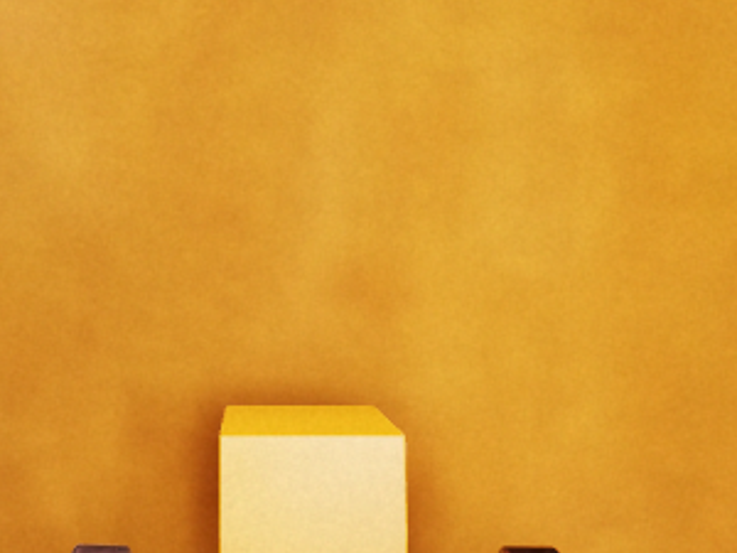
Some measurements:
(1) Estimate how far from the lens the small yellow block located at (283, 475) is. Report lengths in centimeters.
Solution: 10 centimeters.
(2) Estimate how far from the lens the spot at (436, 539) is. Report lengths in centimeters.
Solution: 13 centimeters.
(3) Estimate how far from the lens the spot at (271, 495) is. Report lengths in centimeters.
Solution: 10 centimeters.
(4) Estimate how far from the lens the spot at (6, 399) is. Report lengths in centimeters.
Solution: 12 centimeters.
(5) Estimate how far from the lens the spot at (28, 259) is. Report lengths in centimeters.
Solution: 12 centimeters.
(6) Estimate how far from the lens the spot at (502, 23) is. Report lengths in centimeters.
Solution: 13 centimeters.
